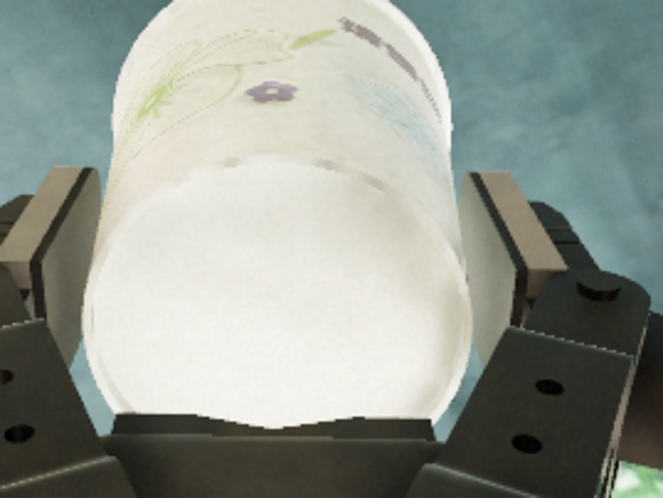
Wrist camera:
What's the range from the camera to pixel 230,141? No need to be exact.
Approx. 0.12 meters
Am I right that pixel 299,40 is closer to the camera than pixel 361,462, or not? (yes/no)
No
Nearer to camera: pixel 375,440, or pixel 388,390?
Pixel 375,440
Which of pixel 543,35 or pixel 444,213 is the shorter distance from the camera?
Pixel 444,213
